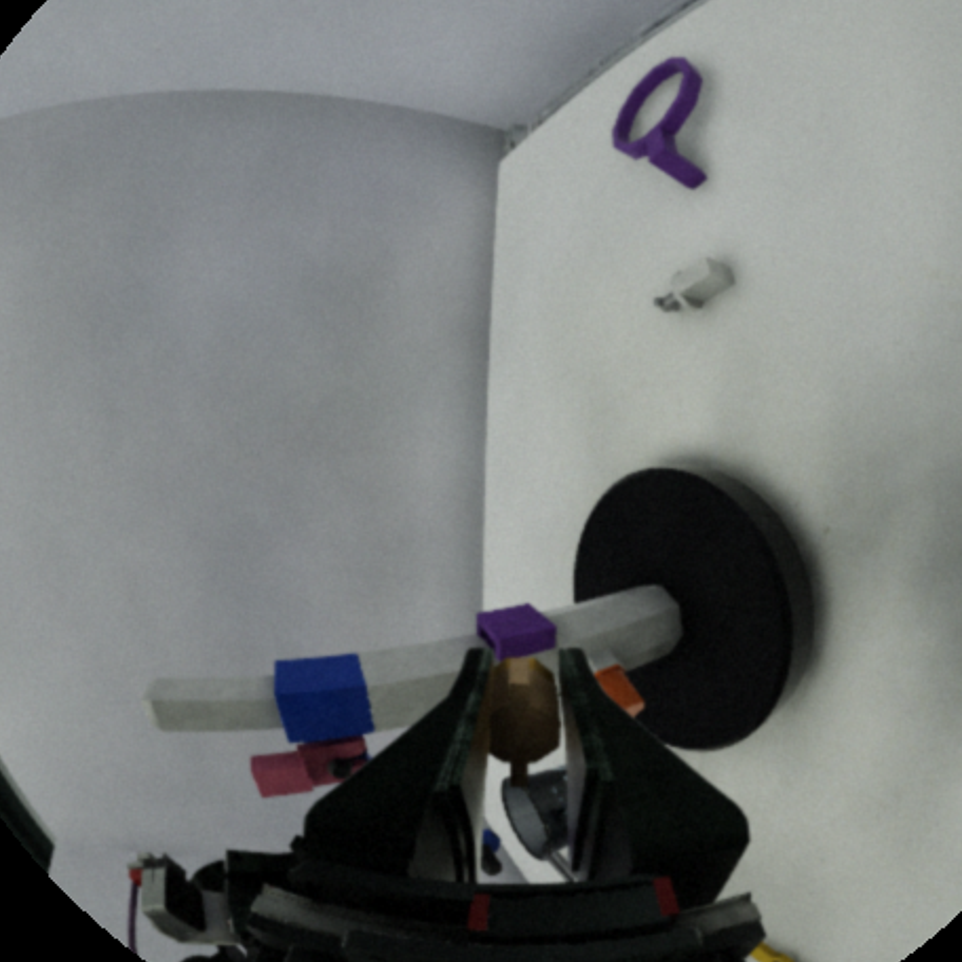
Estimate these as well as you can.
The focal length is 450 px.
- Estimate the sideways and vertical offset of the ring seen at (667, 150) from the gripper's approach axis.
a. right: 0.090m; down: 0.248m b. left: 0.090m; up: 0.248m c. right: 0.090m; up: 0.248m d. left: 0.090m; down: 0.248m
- c. right: 0.090m; up: 0.248m
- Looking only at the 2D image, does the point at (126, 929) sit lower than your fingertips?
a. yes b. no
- a. yes
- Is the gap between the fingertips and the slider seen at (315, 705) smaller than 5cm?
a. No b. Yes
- a. No
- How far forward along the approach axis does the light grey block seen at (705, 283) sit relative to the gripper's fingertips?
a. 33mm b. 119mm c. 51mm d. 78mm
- b. 119mm
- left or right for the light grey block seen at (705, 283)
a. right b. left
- a. right
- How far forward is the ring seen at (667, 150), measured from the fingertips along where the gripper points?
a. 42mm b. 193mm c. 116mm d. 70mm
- c. 116mm
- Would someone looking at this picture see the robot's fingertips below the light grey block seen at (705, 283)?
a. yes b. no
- a. yes
